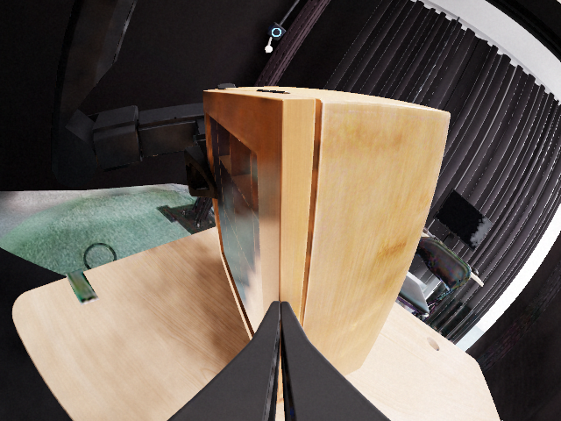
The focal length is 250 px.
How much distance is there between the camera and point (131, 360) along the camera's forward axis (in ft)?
0.522

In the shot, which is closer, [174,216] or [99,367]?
[99,367]

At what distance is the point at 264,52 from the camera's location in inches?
49.38

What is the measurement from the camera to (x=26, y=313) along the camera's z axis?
12.0cm

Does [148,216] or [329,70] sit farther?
[148,216]

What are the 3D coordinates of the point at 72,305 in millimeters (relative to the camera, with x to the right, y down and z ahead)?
(-188, 86, 161)

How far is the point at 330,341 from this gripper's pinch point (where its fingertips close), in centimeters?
6.2

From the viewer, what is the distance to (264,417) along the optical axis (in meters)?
0.037

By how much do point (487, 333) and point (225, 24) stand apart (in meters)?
2.181

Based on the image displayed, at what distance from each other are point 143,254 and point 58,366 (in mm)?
178

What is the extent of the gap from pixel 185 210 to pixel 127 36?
3.739ft

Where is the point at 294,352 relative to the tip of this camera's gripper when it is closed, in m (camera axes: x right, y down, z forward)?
(0.004, -0.005, -0.043)

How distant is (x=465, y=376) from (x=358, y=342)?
1.792 ft

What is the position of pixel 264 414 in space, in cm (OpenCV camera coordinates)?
(-0.3, 4.0, 3.8)

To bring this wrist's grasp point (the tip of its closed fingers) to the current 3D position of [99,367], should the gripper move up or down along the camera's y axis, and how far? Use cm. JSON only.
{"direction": "down", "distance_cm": 8.0}

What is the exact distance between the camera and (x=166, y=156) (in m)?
1.241

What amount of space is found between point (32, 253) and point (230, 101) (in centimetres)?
109.6

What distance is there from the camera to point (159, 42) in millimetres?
771

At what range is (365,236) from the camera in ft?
0.342

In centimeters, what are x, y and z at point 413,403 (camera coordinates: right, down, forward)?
(20.2, 29.5, 26.5)

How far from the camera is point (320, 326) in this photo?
127mm

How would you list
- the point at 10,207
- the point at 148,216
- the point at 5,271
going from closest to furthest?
the point at 5,271 < the point at 10,207 < the point at 148,216

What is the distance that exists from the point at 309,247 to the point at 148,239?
1.276 meters

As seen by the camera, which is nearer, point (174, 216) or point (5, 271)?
point (5, 271)

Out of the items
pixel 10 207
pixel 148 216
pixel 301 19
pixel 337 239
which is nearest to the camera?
pixel 337 239

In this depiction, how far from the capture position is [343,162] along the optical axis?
0.269ft

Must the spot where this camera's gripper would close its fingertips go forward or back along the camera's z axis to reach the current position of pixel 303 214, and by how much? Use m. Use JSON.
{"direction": "back", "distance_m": 0.019}
